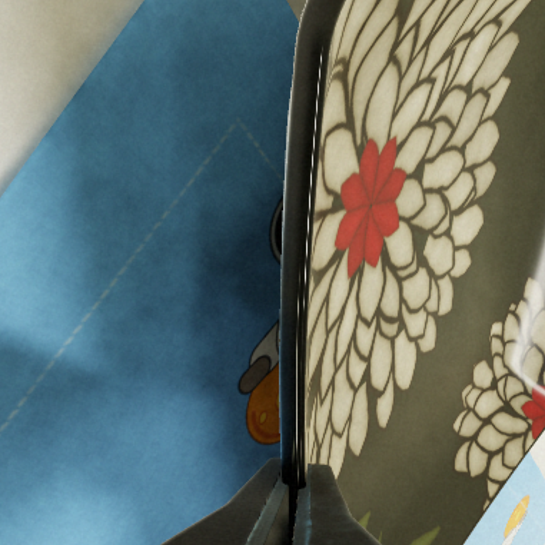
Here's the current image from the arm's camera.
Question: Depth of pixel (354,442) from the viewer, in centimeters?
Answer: 17.4

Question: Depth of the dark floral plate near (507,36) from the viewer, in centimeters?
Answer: 17.5

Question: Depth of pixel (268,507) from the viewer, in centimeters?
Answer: 10.4

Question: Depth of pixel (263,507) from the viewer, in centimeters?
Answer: 10.4

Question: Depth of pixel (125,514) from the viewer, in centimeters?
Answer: 15.1

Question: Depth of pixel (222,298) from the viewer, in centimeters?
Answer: 15.2

